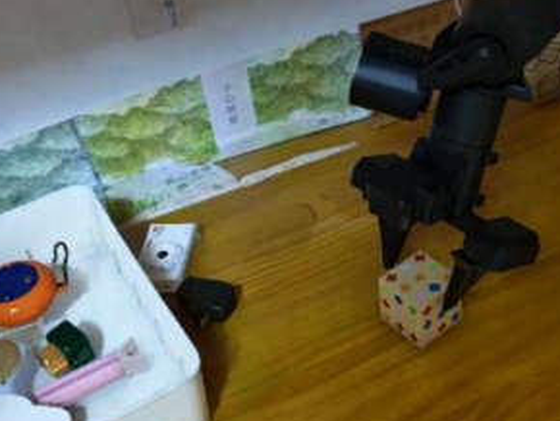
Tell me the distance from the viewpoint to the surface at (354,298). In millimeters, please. It's 840 millimeters away.
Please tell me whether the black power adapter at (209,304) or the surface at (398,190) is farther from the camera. The black power adapter at (209,304) is farther.
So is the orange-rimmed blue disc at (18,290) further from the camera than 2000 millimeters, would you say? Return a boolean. False
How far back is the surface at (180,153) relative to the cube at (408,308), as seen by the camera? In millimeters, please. 314 millimeters.
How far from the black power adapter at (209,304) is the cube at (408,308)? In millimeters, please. Looks like 203 millimeters.
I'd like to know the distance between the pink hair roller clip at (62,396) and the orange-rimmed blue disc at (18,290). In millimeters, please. Roughly 123 millimeters.
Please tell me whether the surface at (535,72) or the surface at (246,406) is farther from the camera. The surface at (535,72), it's more distant.
